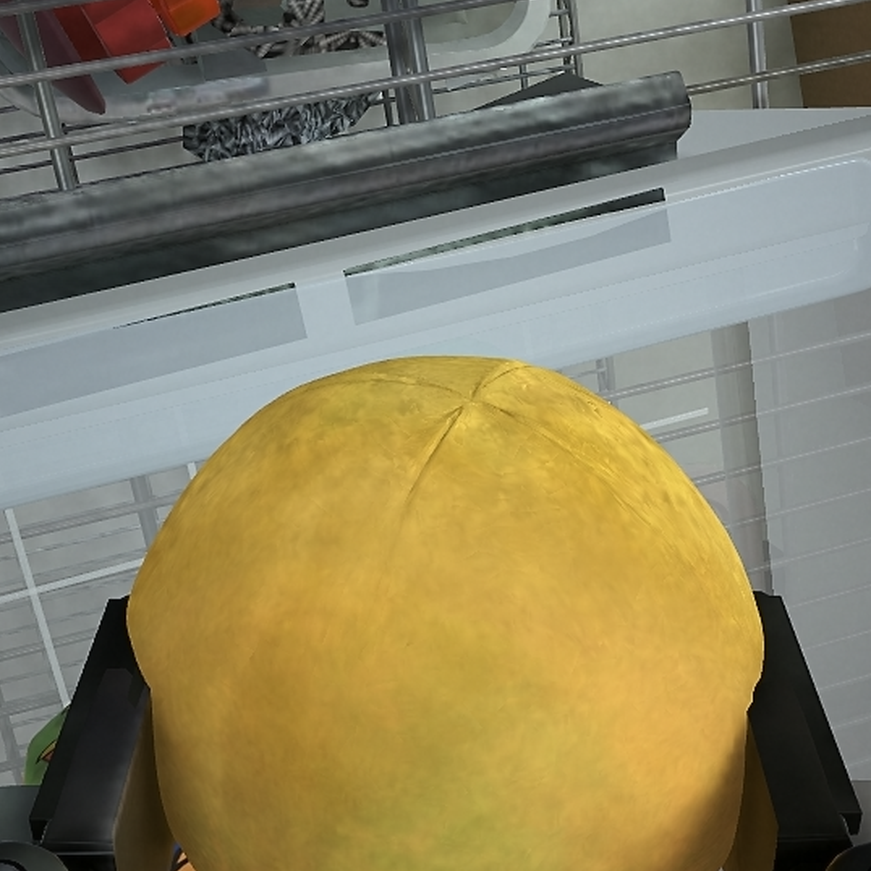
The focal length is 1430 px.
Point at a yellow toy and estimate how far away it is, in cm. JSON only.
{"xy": [480, 706], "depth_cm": 11.7}
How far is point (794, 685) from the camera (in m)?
0.134
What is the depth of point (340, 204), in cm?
20.6
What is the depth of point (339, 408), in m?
0.132
